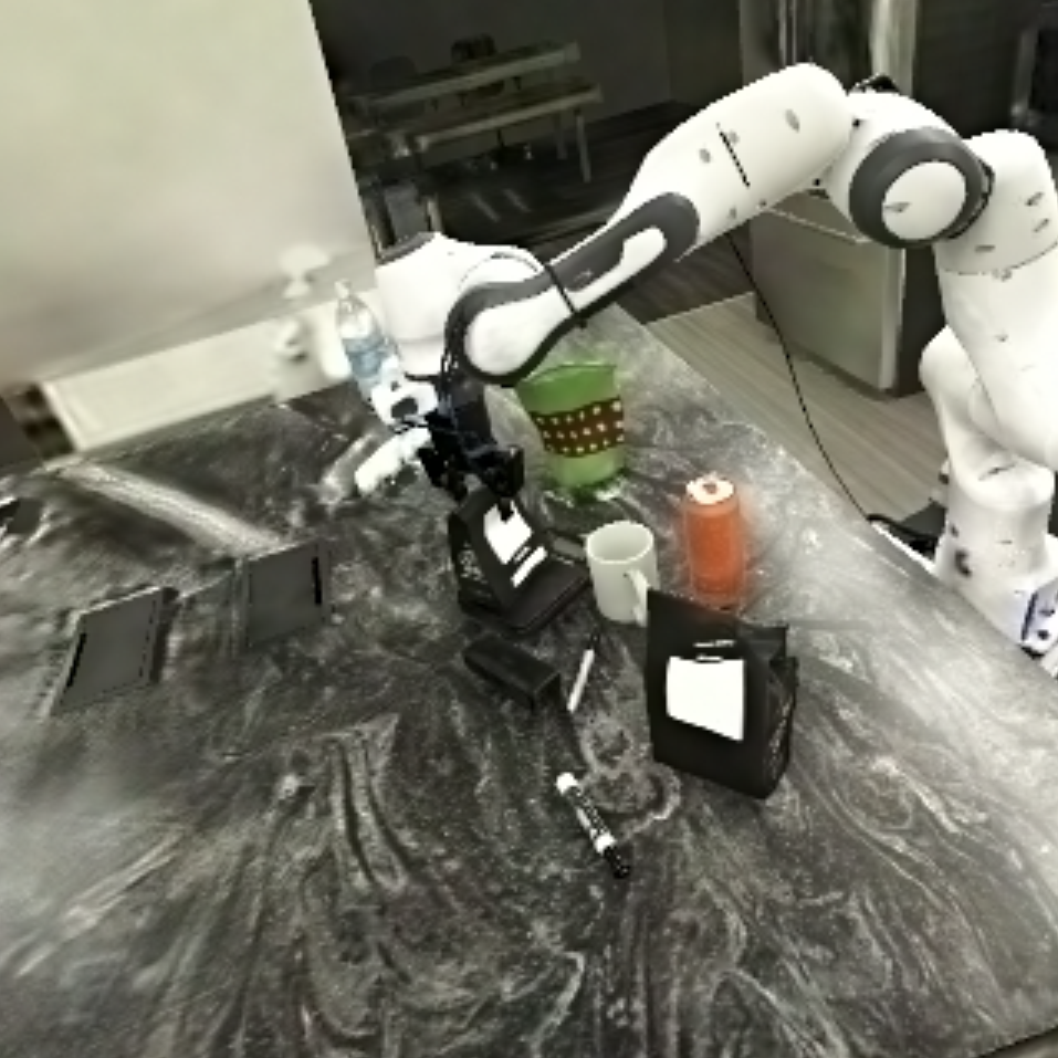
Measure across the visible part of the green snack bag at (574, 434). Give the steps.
Actual size ≈ 19.0 cm
Edge pixels: (563, 364), (583, 483)
Size in the image = √((583 − 563)² + (483 − 364)²) = 121 px
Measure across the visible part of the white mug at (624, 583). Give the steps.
Actual size ≈ 12.3 cm
Edge pixels: (617, 524), (629, 623)
Size in the image = √((629 − 617)² + (623 − 524)²) = 100 px
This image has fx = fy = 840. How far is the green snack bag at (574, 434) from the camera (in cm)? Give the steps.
Depth = focal length × actual size / size in the image = 840 × 19.0 / 121 = 131.9 cm
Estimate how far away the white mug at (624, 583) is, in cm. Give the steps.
Depth = focal length × actual size / size in the image = 840 × 12.3 / 100 = 103.3 cm
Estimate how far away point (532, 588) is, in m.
1.08
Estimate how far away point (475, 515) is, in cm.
101.1
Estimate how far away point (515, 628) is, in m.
1.03
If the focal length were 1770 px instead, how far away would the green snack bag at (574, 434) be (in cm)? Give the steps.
Depth = focal length × actual size / size in the image = 1770 × 19.0 / 121 = 277.9 cm
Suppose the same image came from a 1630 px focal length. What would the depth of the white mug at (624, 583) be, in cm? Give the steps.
Depth = focal length × actual size / size in the image = 1630 × 12.3 / 100 = 200.5 cm
